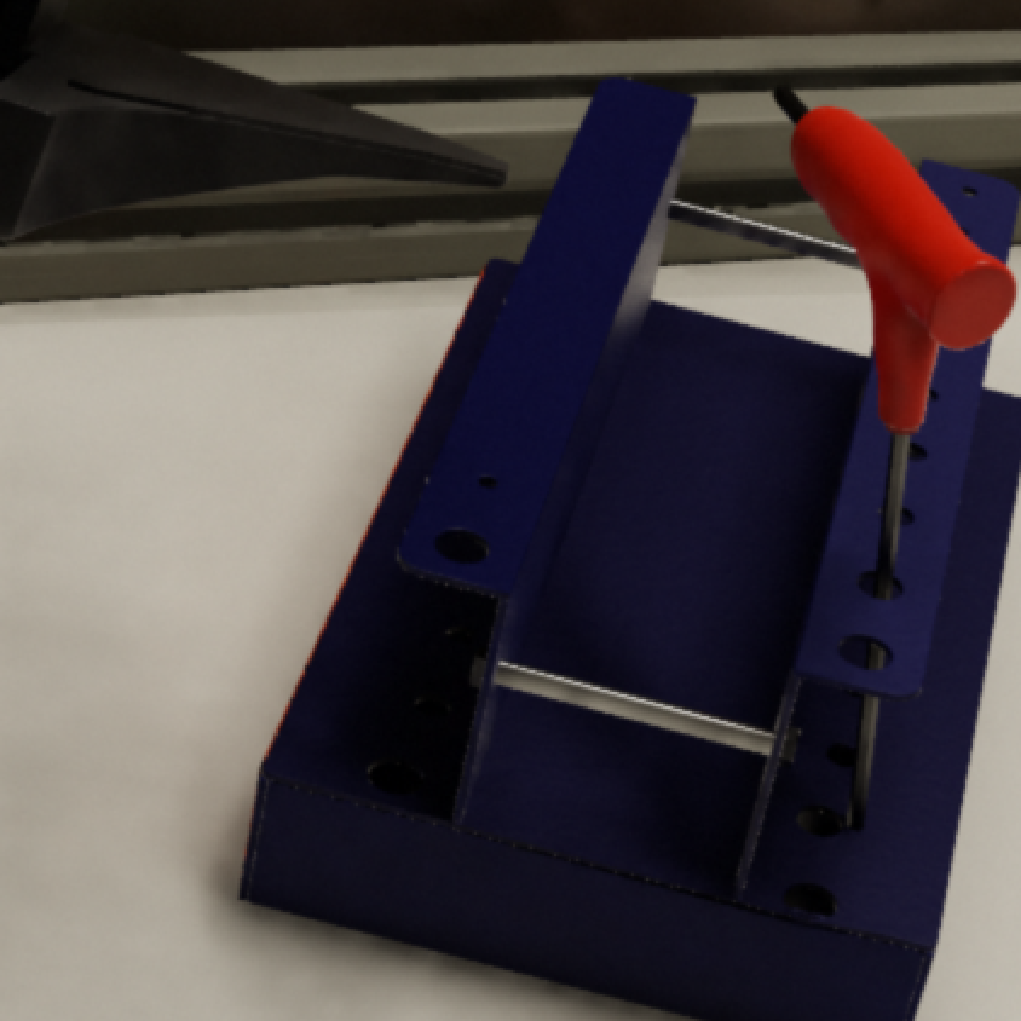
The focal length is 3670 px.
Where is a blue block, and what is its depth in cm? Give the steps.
Pixel: (644, 673)
Edges: (390, 478), (991, 635)
Apparent span = √((991 - 390)² + (635 - 478)²) = 621 px
Real span ≈ 12.2 cm
Depth = focal length × real span / apparent span = 3670 × 12.2 / 621 = 72.1 cm
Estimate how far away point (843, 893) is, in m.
0.648
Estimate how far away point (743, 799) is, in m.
0.664
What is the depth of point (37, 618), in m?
0.709
